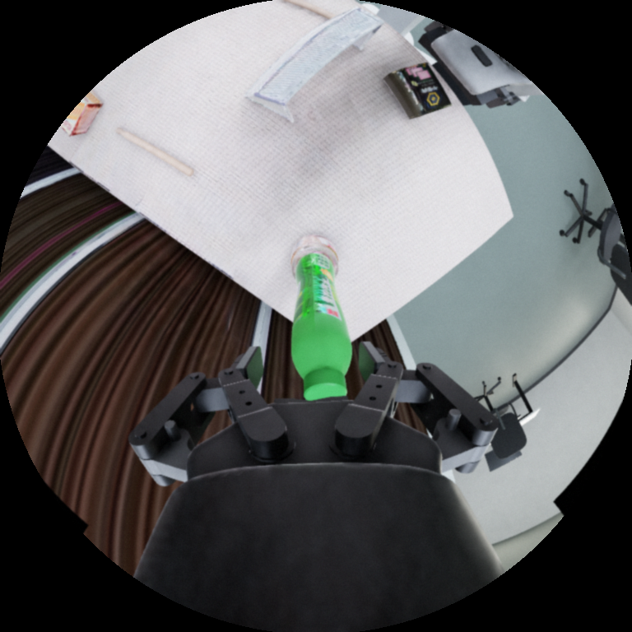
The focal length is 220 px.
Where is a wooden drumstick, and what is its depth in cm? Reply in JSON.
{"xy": [151, 149], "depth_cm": 23.6}
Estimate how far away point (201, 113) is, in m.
0.22
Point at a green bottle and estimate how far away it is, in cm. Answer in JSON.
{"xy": [327, 336], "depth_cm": 20.8}
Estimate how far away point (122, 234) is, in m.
0.30
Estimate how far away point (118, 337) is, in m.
0.25
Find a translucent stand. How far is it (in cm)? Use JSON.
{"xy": [280, 86], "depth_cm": 15.0}
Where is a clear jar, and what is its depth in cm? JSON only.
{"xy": [309, 241], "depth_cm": 36.5}
